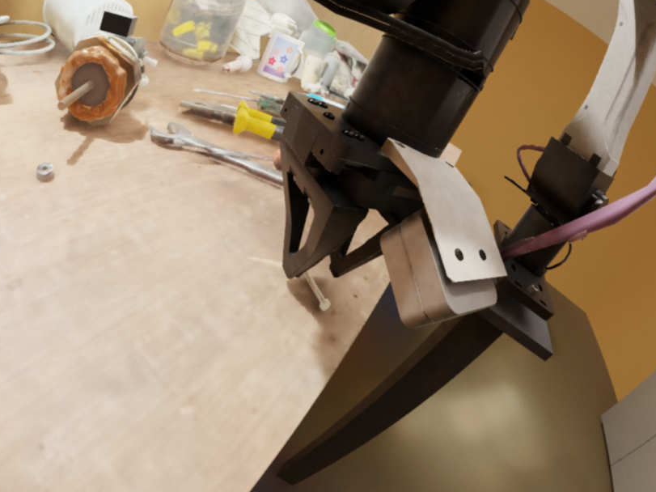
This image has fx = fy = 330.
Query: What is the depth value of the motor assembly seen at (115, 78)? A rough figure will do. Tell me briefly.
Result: The motor assembly seen at (115, 78) sits about 0.22 m away.
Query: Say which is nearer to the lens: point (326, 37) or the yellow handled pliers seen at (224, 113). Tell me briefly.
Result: That would be the yellow handled pliers seen at (224, 113).
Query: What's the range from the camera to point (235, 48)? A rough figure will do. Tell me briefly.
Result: 0.70 m or so.
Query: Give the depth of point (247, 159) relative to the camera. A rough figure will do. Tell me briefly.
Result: 0.31 m, roughly.
